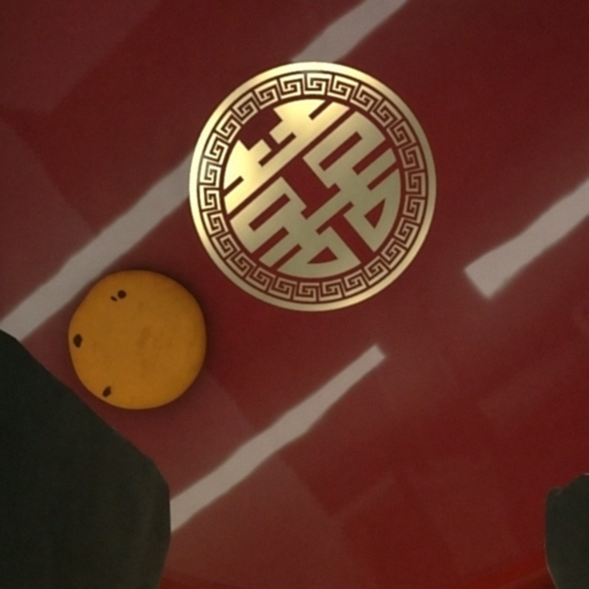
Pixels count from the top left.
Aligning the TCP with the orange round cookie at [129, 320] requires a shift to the left.
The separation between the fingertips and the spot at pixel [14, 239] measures 148 millimeters.
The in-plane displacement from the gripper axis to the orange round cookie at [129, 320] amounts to 56 millimeters left and 14 millimeters down.
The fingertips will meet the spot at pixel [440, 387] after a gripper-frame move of 36 millimeters right, 37 millimeters down and 104 millimeters forward.
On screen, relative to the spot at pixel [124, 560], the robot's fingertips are higher.
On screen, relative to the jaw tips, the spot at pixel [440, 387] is higher.
